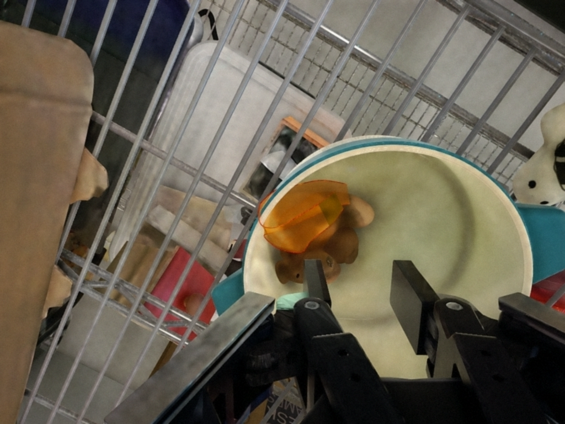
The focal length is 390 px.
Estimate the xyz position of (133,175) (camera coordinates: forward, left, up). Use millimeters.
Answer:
(996, 386, 93)

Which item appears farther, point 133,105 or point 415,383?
point 133,105

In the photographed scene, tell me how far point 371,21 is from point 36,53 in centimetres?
79.2

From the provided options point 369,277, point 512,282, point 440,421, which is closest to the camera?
point 440,421

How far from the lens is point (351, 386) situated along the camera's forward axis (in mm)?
83

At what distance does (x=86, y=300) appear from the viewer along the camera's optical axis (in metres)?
1.137

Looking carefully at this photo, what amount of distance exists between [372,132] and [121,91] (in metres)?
0.757

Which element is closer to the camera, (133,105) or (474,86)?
(133,105)

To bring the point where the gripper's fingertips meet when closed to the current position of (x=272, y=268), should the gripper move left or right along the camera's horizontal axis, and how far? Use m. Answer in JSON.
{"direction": "left", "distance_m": 0.038}

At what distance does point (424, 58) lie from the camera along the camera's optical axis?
2.755ft

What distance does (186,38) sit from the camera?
56.3 centimetres

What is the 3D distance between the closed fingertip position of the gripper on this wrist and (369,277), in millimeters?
66

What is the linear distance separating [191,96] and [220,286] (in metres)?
0.505

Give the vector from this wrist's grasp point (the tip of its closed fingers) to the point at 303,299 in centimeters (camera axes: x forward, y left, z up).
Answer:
(-4.4, 2.5, 0.1)

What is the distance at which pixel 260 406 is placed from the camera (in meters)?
0.944

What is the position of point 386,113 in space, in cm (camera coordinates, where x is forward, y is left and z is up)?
(88.4, -23.9, 22.6)

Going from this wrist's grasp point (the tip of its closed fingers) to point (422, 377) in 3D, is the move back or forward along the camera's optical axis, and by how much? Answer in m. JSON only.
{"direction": "forward", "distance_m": 0.022}

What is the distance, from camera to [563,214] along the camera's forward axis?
0.520ft

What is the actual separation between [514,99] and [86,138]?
0.863 meters

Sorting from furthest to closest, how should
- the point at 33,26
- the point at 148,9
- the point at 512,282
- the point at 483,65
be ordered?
the point at 483,65
the point at 33,26
the point at 148,9
the point at 512,282

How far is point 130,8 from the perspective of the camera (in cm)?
56.3

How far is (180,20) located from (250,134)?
0.638 ft

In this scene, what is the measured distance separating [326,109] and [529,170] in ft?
1.415

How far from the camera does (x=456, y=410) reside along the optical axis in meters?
0.085

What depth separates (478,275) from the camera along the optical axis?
20.6cm

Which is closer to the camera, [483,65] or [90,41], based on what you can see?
[90,41]

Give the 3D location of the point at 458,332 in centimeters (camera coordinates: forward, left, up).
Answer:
(10.9, -5.0, -3.4)
